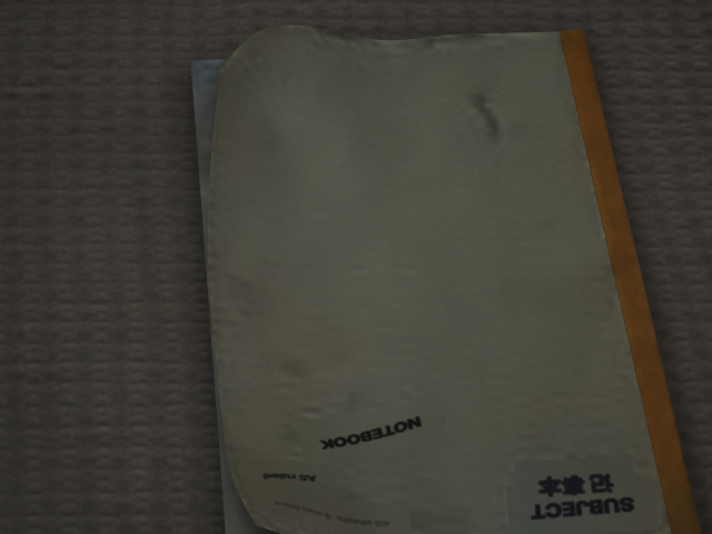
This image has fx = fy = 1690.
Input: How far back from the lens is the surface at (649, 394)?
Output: About 541 mm.
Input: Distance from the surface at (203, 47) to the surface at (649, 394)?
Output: About 213 mm.
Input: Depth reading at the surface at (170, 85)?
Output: About 619 mm.
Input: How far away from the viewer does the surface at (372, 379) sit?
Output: About 543 mm.
